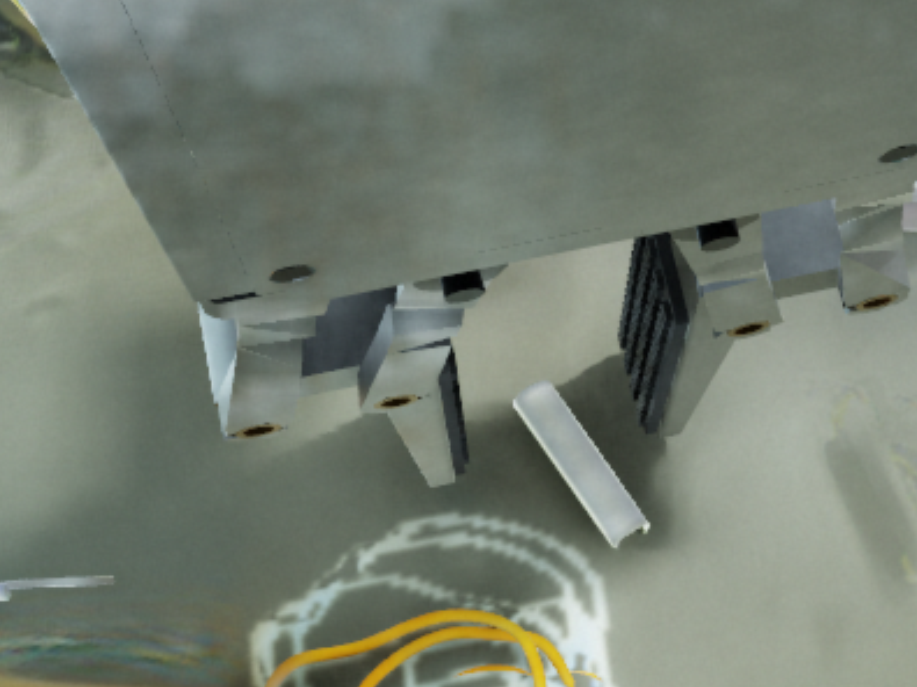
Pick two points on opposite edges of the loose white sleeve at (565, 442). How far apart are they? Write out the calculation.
Actual size ≈ 3.4 cm
Endpoints: (527, 387), (629, 533)
Apparent size = sqrt((629 - 527)^2 + (533 - 387)^2) = 178 px
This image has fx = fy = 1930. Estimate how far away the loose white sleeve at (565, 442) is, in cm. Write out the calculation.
Distance from the camera = focal length * actual size / apparent size = 1930 * 3.4 / 178 = 36.9 cm
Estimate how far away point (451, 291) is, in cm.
20.5
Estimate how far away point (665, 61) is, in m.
0.156
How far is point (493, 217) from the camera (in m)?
0.182
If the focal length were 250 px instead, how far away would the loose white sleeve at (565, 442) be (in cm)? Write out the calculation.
Distance from the camera = focal length * actual size / apparent size = 250 * 3.4 / 178 = 4.8 cm
